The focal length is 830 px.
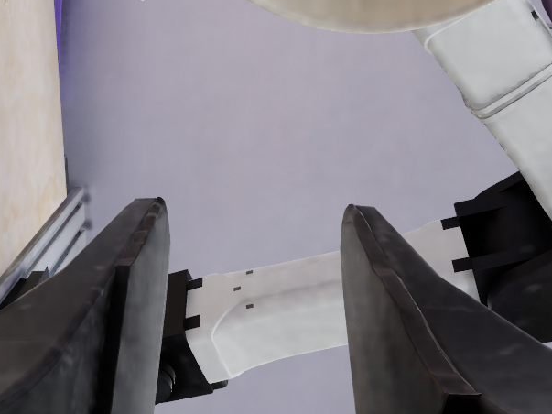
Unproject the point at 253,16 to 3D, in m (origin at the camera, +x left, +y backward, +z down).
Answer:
(0.024, -0.854, -0.197)

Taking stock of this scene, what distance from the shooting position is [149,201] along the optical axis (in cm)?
14.6

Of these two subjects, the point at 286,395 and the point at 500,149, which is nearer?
the point at 500,149

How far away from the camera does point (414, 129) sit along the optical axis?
0.88 metres

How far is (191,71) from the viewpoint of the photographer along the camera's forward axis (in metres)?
0.87

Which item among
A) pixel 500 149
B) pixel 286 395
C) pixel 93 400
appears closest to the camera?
pixel 93 400

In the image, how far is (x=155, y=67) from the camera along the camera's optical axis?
0.87m

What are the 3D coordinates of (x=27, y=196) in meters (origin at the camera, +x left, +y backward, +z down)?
(0.215, -0.703, -0.009)

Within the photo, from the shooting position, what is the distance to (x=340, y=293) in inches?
21.63

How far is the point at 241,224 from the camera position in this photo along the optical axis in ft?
3.01

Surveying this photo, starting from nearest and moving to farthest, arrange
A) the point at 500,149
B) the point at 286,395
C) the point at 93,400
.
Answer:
1. the point at 93,400
2. the point at 500,149
3. the point at 286,395

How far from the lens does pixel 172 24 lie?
86.0 cm

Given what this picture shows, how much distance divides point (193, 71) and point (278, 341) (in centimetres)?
39.3

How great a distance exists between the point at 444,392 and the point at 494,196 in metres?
0.51

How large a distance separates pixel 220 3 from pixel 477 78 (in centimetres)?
46.1

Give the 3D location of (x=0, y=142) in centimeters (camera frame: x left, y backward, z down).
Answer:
(21.4, -63.2, -5.0)

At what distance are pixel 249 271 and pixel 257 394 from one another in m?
0.42

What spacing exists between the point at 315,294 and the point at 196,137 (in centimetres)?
38.1

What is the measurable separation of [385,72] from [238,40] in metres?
0.16

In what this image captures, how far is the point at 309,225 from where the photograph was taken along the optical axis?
915mm

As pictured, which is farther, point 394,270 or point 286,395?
point 286,395

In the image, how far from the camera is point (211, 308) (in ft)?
1.87
